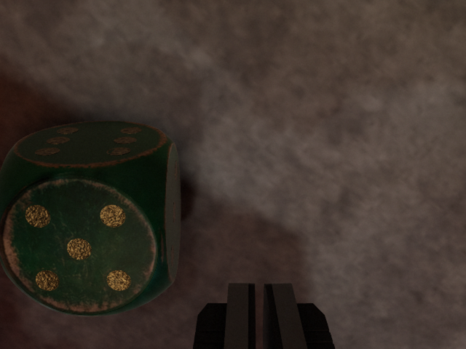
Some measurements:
Distance from the fingertips to the green die: 0.06 metres.
Relative to the camera, point (x=257, y=310) sits at a depth of 0.22 metres.
The side of the gripper that point (x=135, y=277) is on is the left.
Relative to the jaws and in their own frame, point (x=428, y=346) is 0.08 metres right, 0.07 metres down and 0.07 metres forward.
